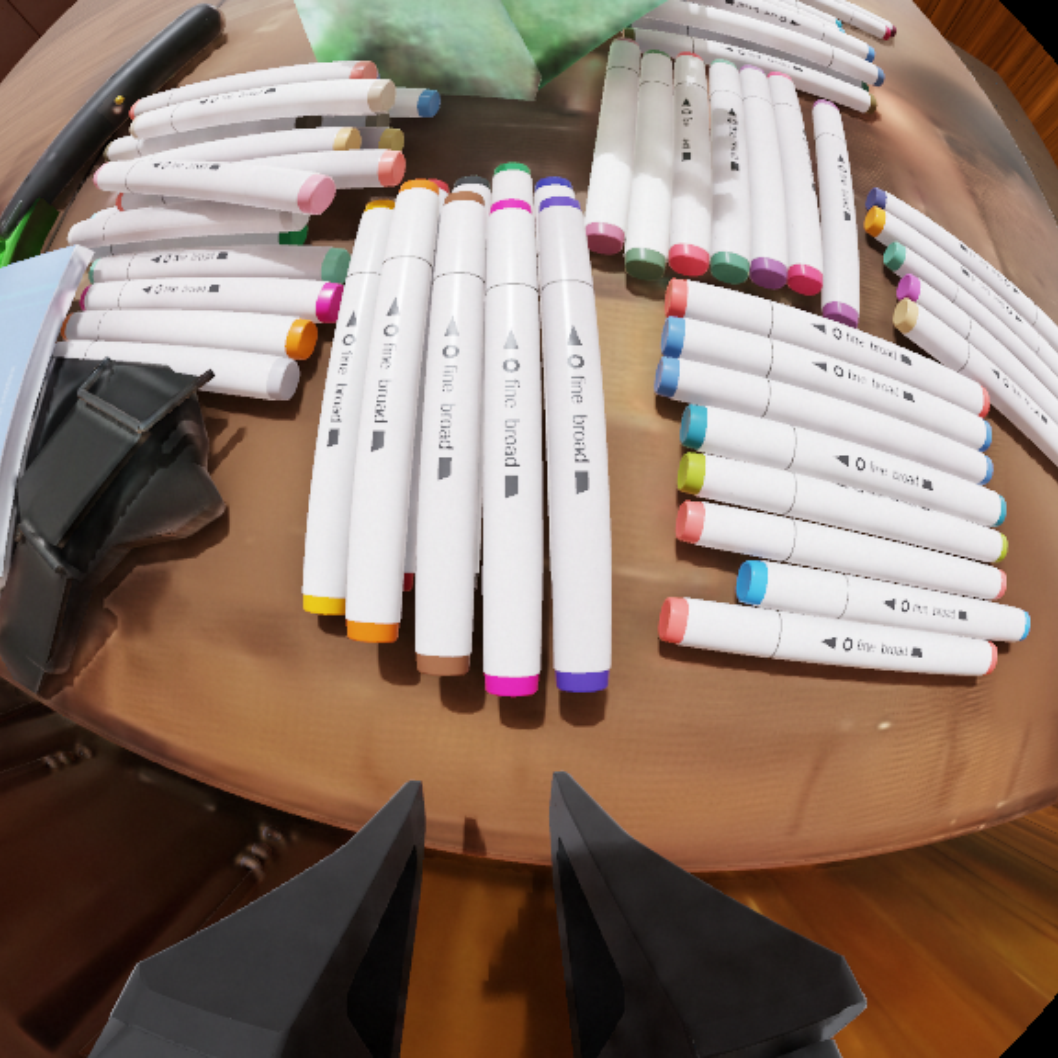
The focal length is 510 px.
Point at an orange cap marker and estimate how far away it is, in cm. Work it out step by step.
Position in the image: (386, 445)
Edges: (358, 446), (413, 451)
Size in pixels = sqrt((413 - 358)^2 + (451 - 446)^2) = 55 px
Physical size ≈ 1.5 cm
Distance = focal length * physical size / size in pixels = 510 * 1.5 / 55 = 13.9 cm
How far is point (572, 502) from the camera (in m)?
0.13
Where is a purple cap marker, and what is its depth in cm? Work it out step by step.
Position in the image: (590, 669)
Edges: (549, 486), (607, 484)
Size in pixels = sqrt((607 - 549)^2 + (486 - 484)^2) = 58 px
Physical size ≈ 1.5 cm
Distance = focal length * physical size / size in pixels = 510 * 1.5 / 58 = 13.2 cm
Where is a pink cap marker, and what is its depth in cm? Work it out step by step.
Position in the image: (509, 474)
Edges: (483, 489), (541, 489)
Size in pixels = 541 - 483 = 58 px
Physical size ≈ 1.5 cm
Distance = focal length * physical size / size in pixels = 510 * 1.5 / 58 = 13.2 cm
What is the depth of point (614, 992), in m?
0.06
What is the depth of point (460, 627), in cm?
12.8
